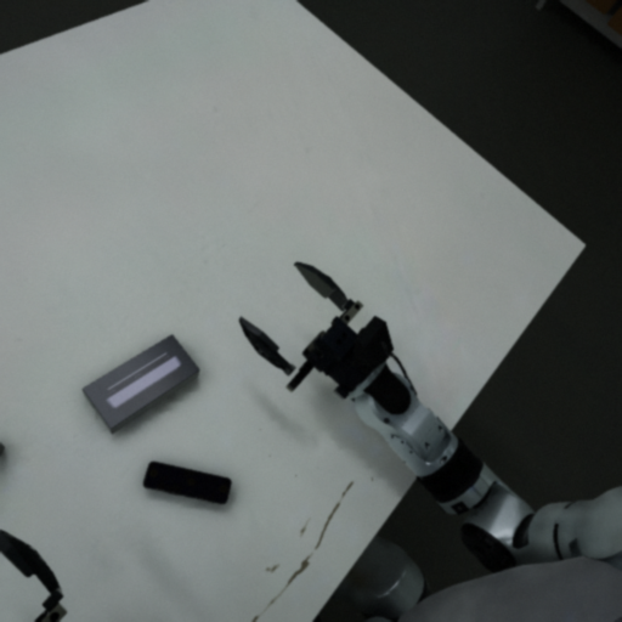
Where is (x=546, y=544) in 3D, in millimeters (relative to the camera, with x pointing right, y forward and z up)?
(210, 474, -209)

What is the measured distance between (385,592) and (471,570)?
0.836 meters

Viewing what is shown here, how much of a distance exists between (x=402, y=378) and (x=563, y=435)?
1317 mm

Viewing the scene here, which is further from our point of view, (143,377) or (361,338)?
(143,377)

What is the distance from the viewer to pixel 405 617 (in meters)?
0.546

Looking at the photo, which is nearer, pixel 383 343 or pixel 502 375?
pixel 383 343

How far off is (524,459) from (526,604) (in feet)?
4.323

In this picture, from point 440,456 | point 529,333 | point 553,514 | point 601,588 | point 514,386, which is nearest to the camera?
point 601,588

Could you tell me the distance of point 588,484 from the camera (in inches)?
62.92

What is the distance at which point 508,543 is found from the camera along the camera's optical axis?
1.755 feet

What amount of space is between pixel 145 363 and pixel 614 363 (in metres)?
1.771

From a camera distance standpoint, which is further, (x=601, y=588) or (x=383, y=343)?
(x=383, y=343)

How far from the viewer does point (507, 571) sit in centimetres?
43.1

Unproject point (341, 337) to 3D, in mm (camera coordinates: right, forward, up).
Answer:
(32, 549, -27)

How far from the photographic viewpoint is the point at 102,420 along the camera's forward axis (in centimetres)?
55.9

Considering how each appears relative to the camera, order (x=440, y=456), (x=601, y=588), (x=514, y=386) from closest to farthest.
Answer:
(x=601, y=588)
(x=440, y=456)
(x=514, y=386)

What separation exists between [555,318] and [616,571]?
1638mm

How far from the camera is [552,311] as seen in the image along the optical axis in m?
1.875

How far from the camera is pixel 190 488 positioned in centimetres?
54.3

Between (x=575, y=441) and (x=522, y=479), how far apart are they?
247mm

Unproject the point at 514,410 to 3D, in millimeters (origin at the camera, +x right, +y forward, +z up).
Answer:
(632, 1646, -308)

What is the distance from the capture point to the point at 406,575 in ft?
2.285

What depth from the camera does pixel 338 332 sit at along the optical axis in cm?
55.0
